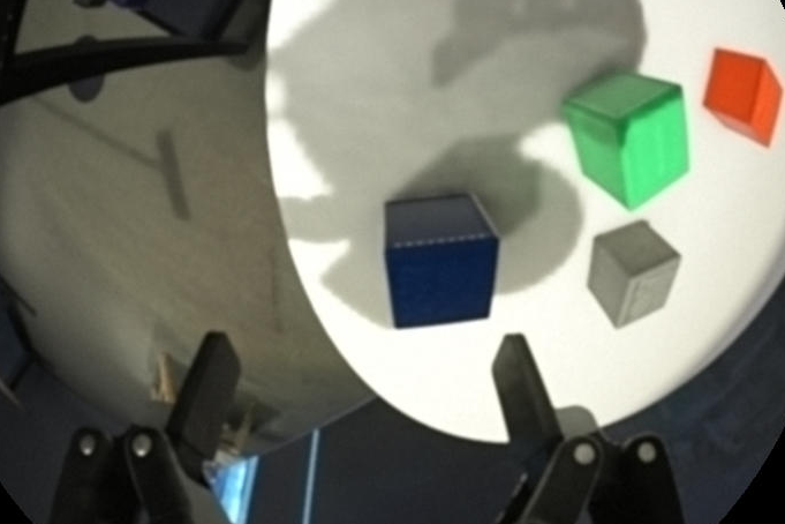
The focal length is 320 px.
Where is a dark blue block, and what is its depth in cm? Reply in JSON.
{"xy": [453, 268], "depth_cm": 13.9}
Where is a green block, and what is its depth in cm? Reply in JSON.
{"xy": [638, 125], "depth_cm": 10.3}
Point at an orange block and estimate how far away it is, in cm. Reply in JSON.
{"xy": [711, 104], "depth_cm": 12.6}
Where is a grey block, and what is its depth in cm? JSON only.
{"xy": [636, 269], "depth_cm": 15.1}
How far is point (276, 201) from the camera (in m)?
0.98
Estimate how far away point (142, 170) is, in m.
0.91
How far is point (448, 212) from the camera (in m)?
0.16
